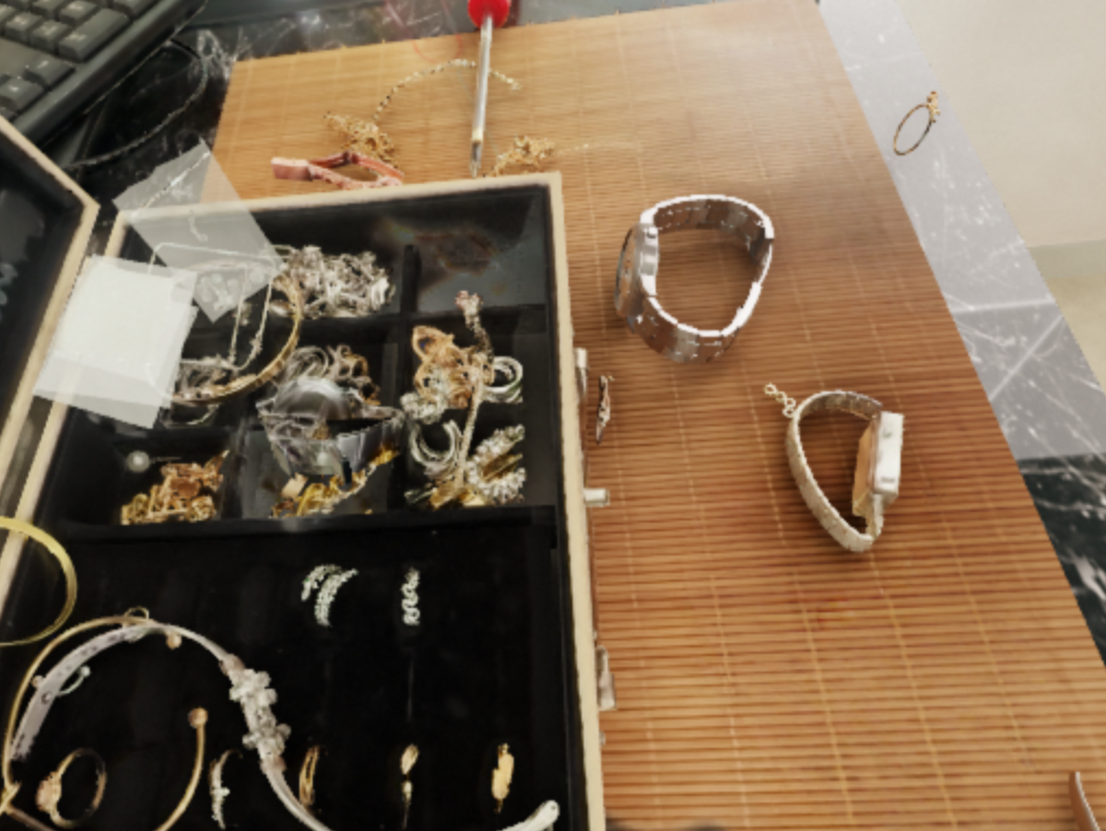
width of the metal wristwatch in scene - 0.056m
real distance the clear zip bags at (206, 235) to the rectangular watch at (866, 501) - 0.254m
